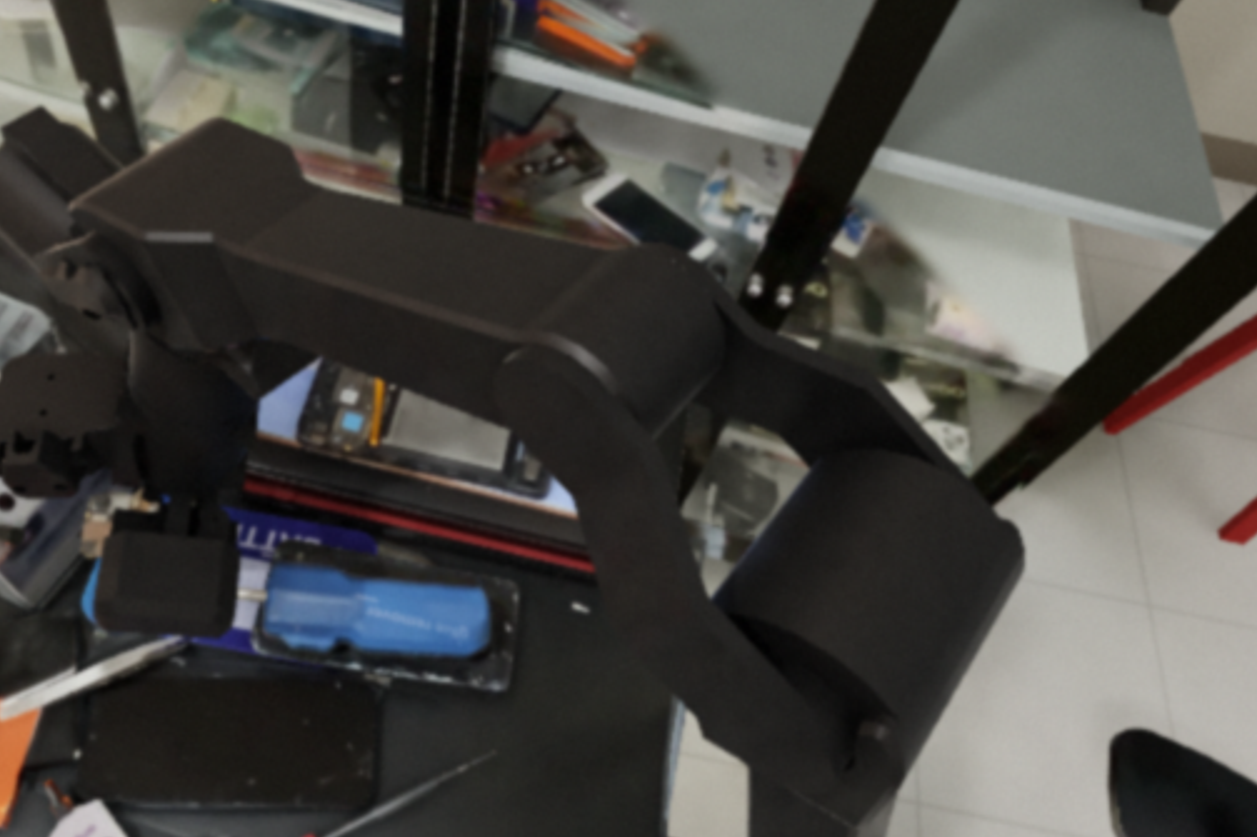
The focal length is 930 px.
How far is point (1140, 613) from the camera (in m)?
1.513
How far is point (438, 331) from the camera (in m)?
0.228
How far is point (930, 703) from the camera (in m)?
0.199
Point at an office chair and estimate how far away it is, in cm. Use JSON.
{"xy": [1208, 818], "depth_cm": 59.9}
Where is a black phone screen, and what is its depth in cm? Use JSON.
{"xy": [251, 738], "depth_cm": 55.3}
